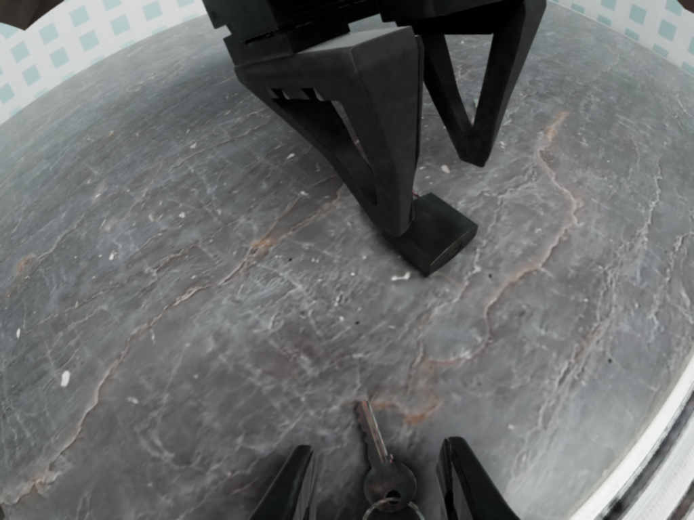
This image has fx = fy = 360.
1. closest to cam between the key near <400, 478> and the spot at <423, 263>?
key near <400, 478>
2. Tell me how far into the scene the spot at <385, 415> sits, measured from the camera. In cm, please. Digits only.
11.7
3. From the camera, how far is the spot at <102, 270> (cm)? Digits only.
16.5
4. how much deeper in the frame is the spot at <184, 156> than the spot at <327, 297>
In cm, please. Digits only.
6.9
